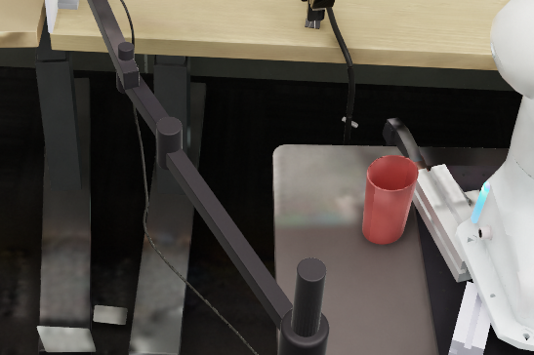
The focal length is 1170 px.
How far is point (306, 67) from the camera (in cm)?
256.7
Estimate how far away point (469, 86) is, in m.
2.590
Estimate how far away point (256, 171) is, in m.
2.396
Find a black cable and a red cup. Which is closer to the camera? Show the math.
Black cable: pixel (347, 133), depth ≈ 153.4 cm
Red cup: pixel (388, 214), depth ≈ 133.1 cm
Depths: 133.1 < 153.4
Closer to the camera: red cup
